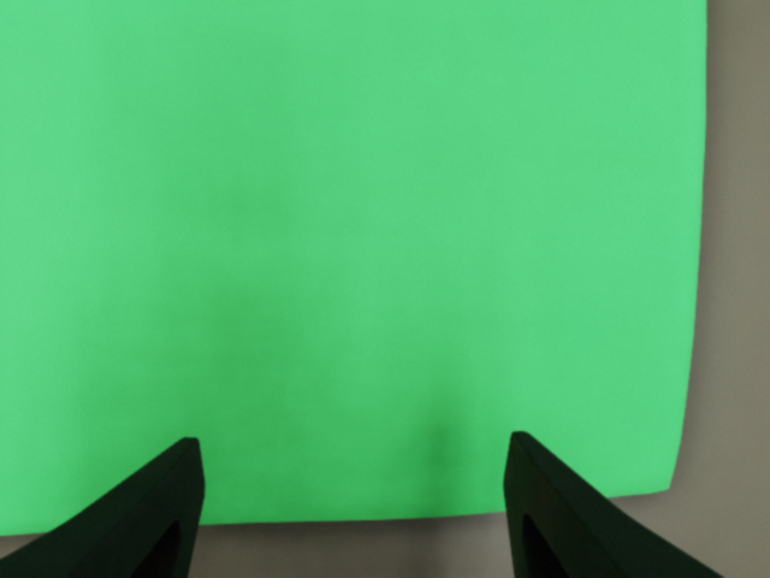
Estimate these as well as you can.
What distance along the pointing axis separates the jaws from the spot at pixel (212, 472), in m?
0.032 m ahead.

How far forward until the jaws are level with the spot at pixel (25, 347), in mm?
47 mm along the approach axis.

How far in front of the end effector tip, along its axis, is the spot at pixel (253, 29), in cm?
About 8.6 cm along the axis.

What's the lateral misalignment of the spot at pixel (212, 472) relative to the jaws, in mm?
Probably 40 mm to the left.

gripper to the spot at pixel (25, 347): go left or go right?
Left!

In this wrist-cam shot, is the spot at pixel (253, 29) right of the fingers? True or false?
False.

